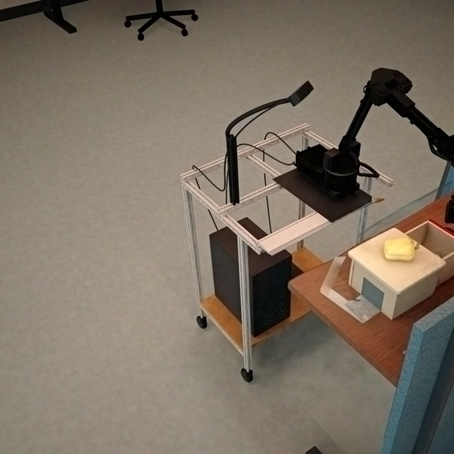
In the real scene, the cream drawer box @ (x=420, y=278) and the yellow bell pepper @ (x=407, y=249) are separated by 6.7 centimetres, point to point.
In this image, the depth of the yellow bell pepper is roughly 115.2 centimetres.
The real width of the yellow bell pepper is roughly 6.7 centimetres.
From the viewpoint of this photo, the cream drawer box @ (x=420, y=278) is 113.9 centimetres away.
